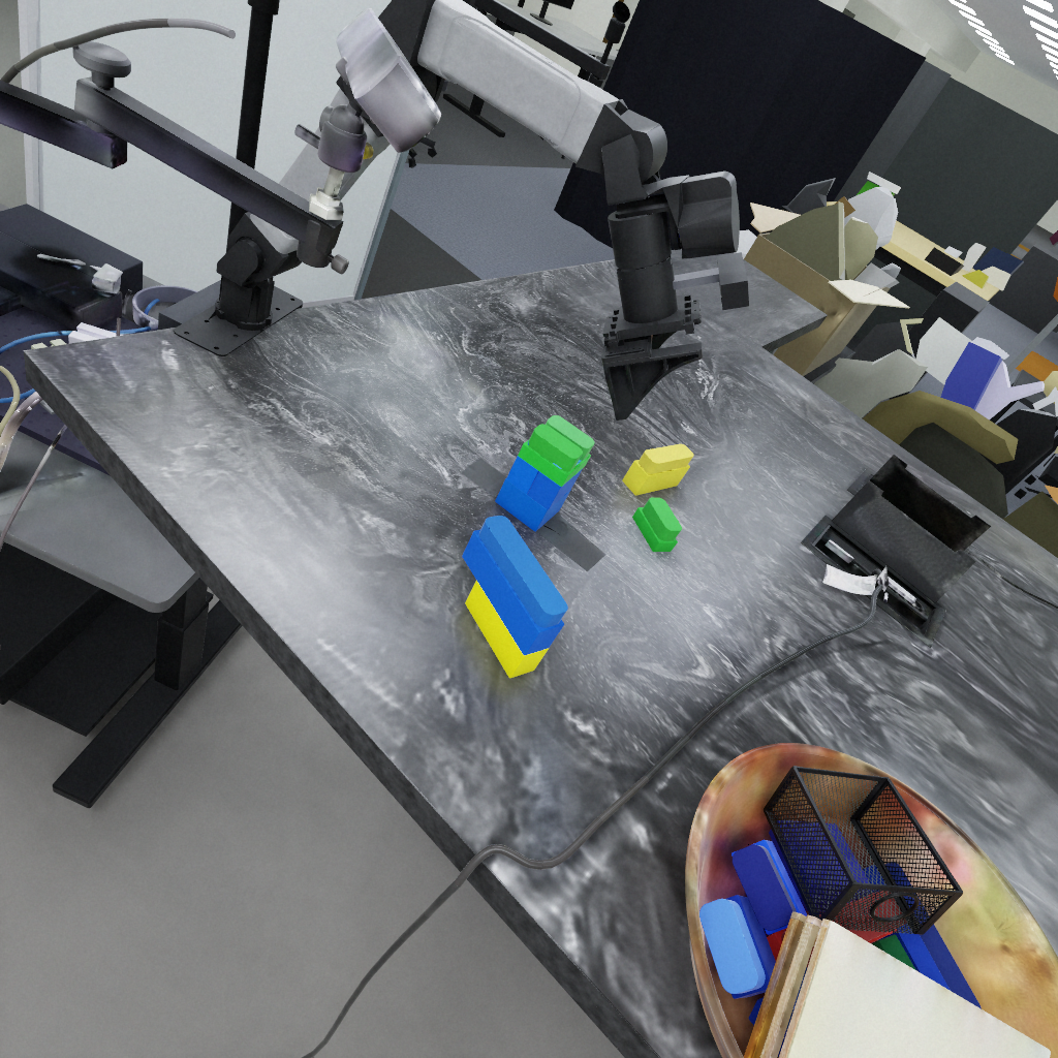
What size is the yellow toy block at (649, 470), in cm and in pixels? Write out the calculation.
Actual span ≈ 9.9 cm
Endpoints: (624, 476), (690, 461)
Span in pixels = sqrt((690 - 624)^2 + (476 - 461)^2) = 68 px
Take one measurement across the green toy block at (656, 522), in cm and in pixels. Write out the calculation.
Actual span ≈ 6.8 cm
Endpoints: (645, 503), (672, 548)
Span in pixels = sqrt((672 - 645)^2 + (548 - 503)^2) = 52 px
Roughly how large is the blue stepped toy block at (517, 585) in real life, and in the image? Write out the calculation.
Actual span ≈ 12.9 cm
Endpoints: (481, 527), (552, 641)
Span in pixels = sqrt((552 - 481)^2 + (641 - 527)^2) = 134 px
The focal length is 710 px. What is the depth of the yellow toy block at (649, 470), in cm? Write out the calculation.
Depth = focal length * actual span / span in pixels = 710 * 9.9 / 68 = 103.4 cm
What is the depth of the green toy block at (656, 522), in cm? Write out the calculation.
Depth = focal length * actual span / span in pixels = 710 * 6.8 / 52 = 92.8 cm
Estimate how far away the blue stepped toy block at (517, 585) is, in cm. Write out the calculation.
Depth = focal length * actual span / span in pixels = 710 * 12.9 / 134 = 68.4 cm
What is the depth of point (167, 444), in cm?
73.2
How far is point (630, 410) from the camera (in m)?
0.78
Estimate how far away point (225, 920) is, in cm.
130.4
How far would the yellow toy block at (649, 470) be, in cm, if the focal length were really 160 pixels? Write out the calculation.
Depth = focal length * actual span / span in pixels = 160 * 9.9 / 68 = 23.3 cm
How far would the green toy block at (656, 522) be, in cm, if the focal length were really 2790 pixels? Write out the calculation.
Depth = focal length * actual span / span in pixels = 2790 * 6.8 / 52 = 364.8 cm
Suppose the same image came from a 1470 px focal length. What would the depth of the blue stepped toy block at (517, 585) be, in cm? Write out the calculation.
Depth = focal length * actual span / span in pixels = 1470 * 12.9 / 134 = 141.5 cm
